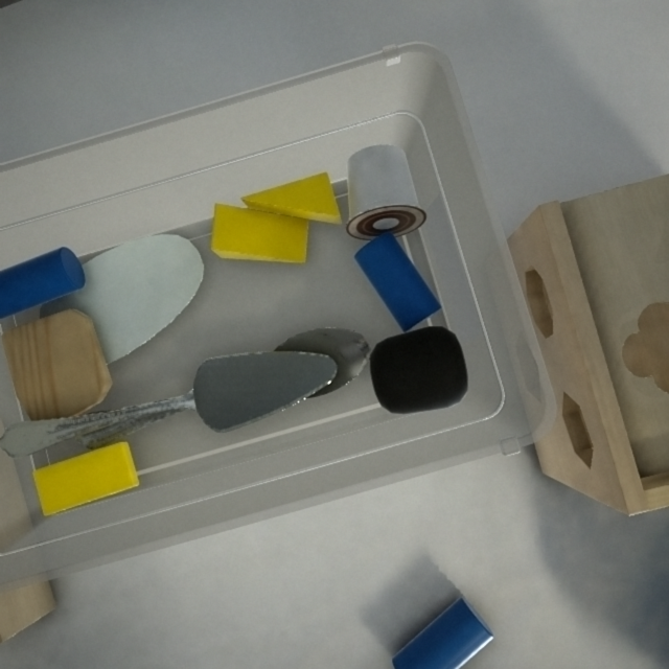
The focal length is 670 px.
> Is it more than 67 cm from the camera to the point at (7, 636)? Reply YES or NO.
NO
> For this image, determine the depth of the yellow block at (86, 485). Measure in centimeters. Digits only.
41.5
> what depth is the point at (557, 124) at
Measure in centimeters. Digits only.
44.2
> Looking at this photo, what's the depth of the blue cylinder at (401, 275), in centimeters? Digits only.
40.4
> Could you estimate how far the cake server at (220, 401) is from the camera, in centimeters? Digits only.
41.7
> Determine the distance from the yellow block at (86, 485) to the point at (15, 626). Measure in centimeters. Digits only.
8.6
> Determine the additional camera distance of the point at (594, 66) over the point at (15, 626). Measure in centimeters. Digits only.
5.9
> Depth of the point at (76, 656) from the viewer, in centimeters? Digits only.
43.0
